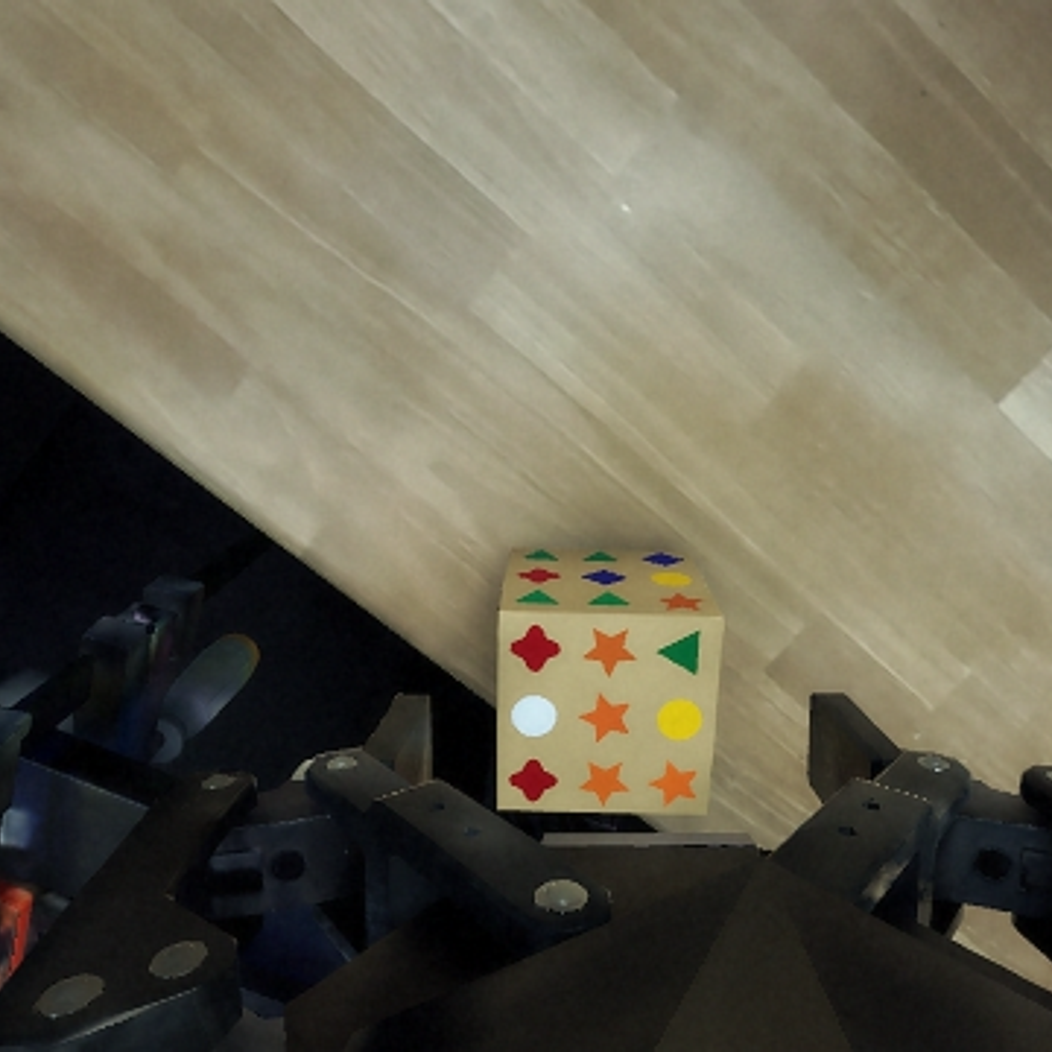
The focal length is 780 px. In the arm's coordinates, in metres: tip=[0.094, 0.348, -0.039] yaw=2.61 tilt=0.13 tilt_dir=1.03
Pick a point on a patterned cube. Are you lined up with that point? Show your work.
Patterned cube: at (577, 644)
Spot straight below the gripper: (615, 699)
Gap right in the image ≈ -0.009 m
Gap up in the image ≈ 0.016 m
Image right, in the arm's axes = (cos(yaw), sin(yaw)) = (cos(2.61), sin(2.61)) = (-0.862, 0.507)
Image up, in the arm's axes = (-sin(yaw), cos(yaw)) = (-0.507, -0.862)
Move = gap right * image right + gap up * image up = -0.009 * (-0.862, 0.507) + 0.016 * (-0.507, -0.862) = (0.000, -0.018) m
New position = tip + move = (0.094, 0.348) + (0.000, -0.018) = (0.094, 0.330) m
Length of the move = sqrt(0.000^2 + (-0.018)^2) = 0.018 m
Lined up (within 0.02 m)? 0.018 < 0.02, so yes
